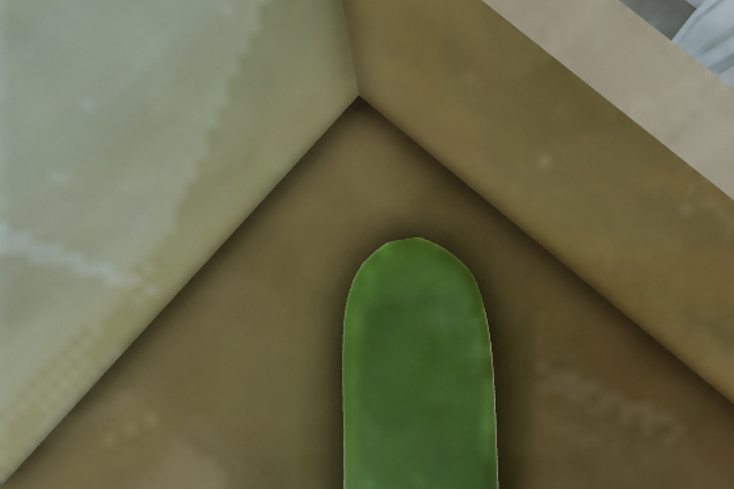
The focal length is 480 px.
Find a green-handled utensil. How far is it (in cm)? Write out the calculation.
Pixel: (431, 477)
Opposite edges: (343, 415), (495, 417)
Size in pixels = sqrt((495 - 343)^2 + (417 - 415)^2) = 152 px
Actual size: about 3.3 cm
Distance from the camera = focal length * actual size / size in pixels = 480 * 3.3 / 152 = 10.4 cm
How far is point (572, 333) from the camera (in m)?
0.129
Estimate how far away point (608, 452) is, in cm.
12.4
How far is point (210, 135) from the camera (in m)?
0.081
